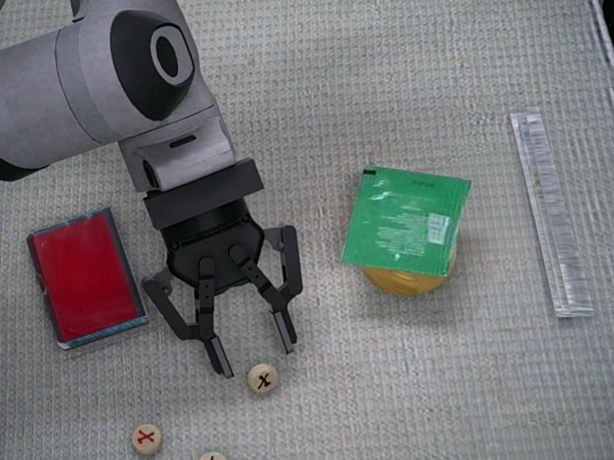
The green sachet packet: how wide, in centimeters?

9cm

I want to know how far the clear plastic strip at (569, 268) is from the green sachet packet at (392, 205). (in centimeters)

17cm

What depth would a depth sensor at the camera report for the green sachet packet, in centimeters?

135cm

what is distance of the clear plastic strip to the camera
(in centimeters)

137cm

